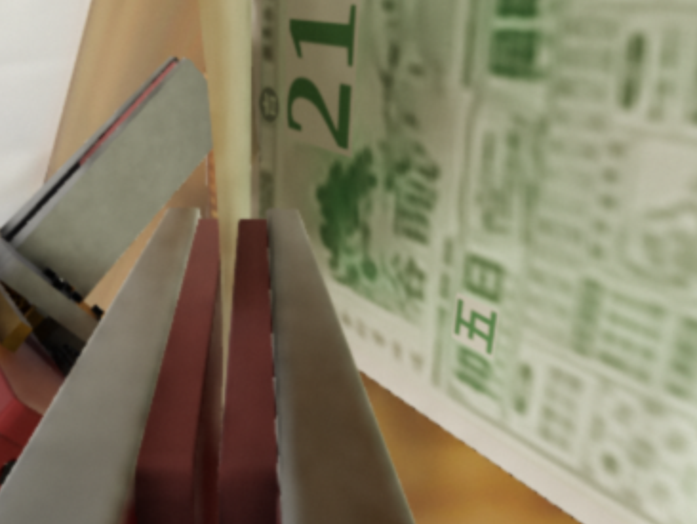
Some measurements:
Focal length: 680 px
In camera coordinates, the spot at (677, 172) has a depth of 4 in.
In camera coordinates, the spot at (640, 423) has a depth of 5 in.
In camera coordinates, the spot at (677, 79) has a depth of 4 in.
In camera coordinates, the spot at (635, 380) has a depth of 5 in.
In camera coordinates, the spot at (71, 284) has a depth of 7 in.
